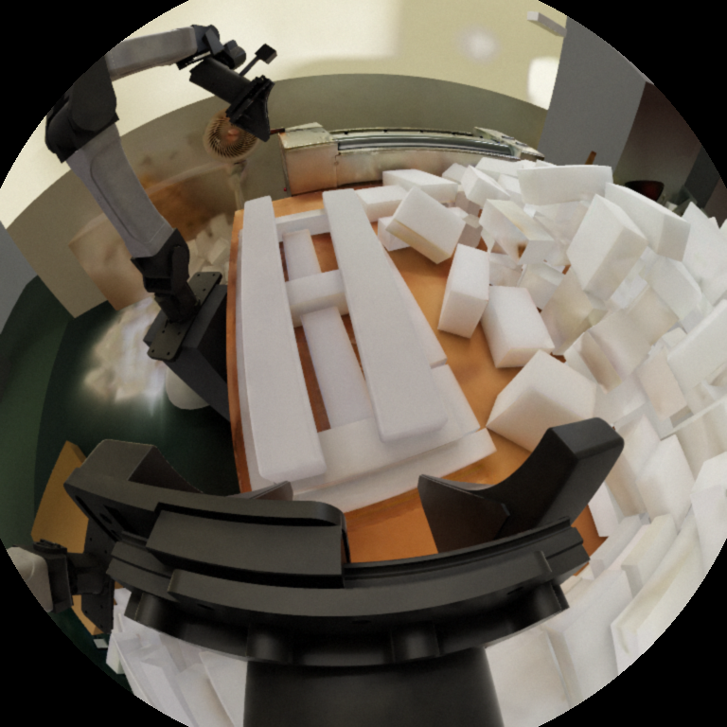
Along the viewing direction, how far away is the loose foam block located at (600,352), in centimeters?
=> Approximately 21.7 centimeters
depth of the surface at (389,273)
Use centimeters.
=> Approximately 34.0 centimeters
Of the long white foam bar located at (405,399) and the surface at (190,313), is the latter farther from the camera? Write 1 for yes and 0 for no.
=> 1
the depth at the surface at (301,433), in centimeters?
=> Approximately 21.5 centimeters
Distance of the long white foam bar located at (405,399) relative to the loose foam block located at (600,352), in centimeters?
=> Approximately 21.7 centimeters
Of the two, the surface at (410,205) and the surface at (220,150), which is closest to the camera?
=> The surface at (410,205)
